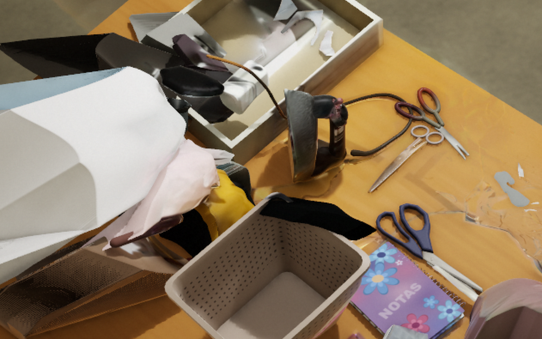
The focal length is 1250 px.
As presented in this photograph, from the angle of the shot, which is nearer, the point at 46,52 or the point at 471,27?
the point at 46,52

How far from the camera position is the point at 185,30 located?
8.527 feet

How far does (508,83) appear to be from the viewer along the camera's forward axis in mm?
3509

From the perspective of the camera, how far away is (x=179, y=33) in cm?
258.7

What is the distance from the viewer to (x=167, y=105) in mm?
2315

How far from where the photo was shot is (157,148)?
225.0cm

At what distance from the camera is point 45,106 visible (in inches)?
90.04

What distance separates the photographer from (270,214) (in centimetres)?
217.3

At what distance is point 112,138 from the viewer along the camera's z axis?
7.341 ft

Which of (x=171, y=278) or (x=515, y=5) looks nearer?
(x=171, y=278)

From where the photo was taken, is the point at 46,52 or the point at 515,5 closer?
the point at 46,52

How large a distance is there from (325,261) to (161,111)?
40.9 centimetres

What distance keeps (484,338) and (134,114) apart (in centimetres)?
73.9

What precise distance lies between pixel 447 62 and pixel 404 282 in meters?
1.402

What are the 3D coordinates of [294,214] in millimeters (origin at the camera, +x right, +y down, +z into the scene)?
(40, 78, 2151)

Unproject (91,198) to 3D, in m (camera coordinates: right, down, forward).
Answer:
(-0.318, 0.052, 2.212)

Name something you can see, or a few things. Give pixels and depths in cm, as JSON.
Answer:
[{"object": "pale pink fabric", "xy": [186, 166], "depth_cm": 225.6}, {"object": "black cloth", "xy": [308, 210], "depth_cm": 214.2}, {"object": "blue handled scissors", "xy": [419, 234], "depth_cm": 235.6}, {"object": "dark grey iron", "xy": [303, 153], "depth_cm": 236.5}, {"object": "beige basket", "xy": [254, 264], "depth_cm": 227.1}]

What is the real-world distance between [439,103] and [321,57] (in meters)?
0.272
